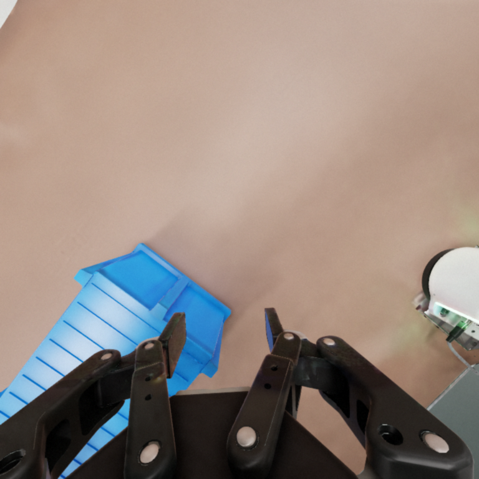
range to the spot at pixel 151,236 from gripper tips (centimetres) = 34.5
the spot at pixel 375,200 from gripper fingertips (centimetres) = 43.6
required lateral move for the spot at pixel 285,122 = right
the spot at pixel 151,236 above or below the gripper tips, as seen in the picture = above
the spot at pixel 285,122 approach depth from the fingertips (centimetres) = 29.5
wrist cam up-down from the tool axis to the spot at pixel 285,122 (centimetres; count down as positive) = -27.1
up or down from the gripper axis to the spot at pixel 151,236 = up
